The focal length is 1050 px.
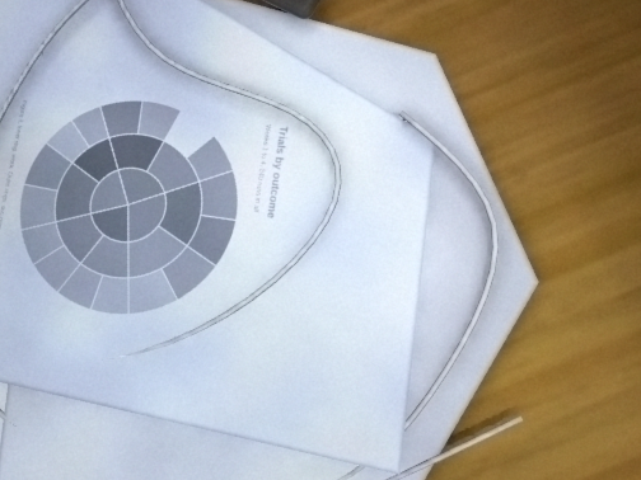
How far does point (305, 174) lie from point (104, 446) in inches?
6.34

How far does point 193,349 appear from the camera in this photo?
499mm

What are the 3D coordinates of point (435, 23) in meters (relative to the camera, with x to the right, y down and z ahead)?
(0.058, -0.110, 0.532)

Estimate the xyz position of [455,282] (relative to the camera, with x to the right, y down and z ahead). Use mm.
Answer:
(64, 20, 501)

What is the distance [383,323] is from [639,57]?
0.605 ft

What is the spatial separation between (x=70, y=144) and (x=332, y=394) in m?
0.181

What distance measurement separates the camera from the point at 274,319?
0.500 metres

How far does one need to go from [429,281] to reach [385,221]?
35mm

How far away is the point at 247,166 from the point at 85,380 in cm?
12.9

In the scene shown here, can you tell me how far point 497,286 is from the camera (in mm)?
499

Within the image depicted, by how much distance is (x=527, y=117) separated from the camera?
520 millimetres

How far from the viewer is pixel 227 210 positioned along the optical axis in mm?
513

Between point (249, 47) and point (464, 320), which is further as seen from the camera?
point (249, 47)

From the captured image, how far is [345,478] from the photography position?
0.483 meters

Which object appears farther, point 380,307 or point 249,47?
point 249,47

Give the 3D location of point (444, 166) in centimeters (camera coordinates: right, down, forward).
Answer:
(6.1, -3.6, 51.4)

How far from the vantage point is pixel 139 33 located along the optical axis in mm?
529

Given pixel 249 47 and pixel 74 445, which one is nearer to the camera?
pixel 74 445

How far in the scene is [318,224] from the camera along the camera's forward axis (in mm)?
509

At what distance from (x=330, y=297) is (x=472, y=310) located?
6.8 centimetres

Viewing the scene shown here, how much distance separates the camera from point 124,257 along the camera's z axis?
511mm
